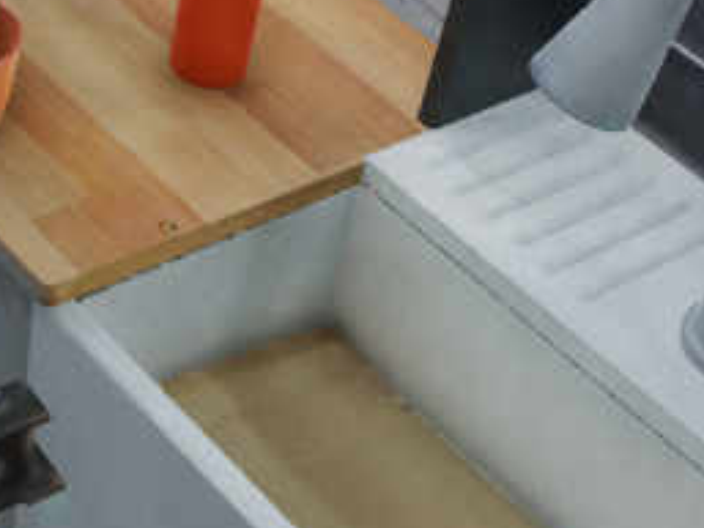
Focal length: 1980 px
The actual distance between point (116, 39) and the red bottle at pixel (215, 23) is close to 6.3 cm.
The picture puts the red bottle at pixel (215, 23) at a depth of 82.5 cm.
The depth of point (387, 244) is 83.9 cm.
In this image, the depth of point (116, 39) is roughly 86.7 cm.
Point (121, 474) lies at a distance from point (299, 274) of about 14.4 cm.
Point (299, 274) sits 85.1 cm from the camera.
The depth at point (121, 474) is 74.7 cm.
The camera is separated from point (439, 384) by 84.5 cm.
